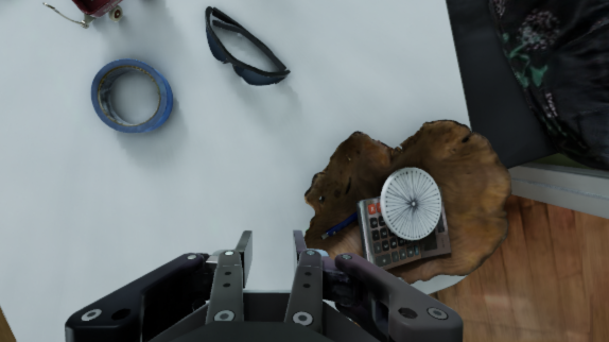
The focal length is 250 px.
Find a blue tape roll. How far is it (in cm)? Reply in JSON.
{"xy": [110, 118], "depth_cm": 32.1}
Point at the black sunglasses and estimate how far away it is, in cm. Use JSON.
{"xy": [241, 67], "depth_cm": 31.9}
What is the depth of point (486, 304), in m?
1.253
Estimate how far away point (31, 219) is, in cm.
34.8
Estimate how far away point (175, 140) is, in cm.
35.6
